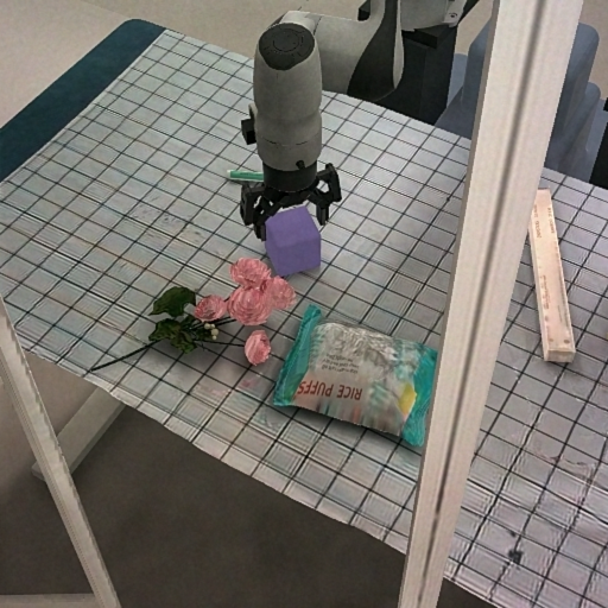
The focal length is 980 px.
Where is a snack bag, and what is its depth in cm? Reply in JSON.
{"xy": [397, 398], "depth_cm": 130.4}
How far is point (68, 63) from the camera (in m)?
2.88
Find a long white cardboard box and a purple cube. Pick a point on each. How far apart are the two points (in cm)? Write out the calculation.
Long white cardboard box: at (556, 329), depth ≈ 138.5 cm
Purple cube: at (290, 254), depth ≈ 144.7 cm
Gap in the image plane ≈ 39.3 cm
Depth gap = 144.7 - 138.5 = 6.2 cm
Total distance = √(gap in the image plane² + depth gap²) = √(39.3² + 6.2²) = 39.8 cm
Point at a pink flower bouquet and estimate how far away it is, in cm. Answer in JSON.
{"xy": [173, 301], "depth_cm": 140.6}
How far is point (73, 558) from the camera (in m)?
1.91
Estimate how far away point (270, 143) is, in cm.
127.0
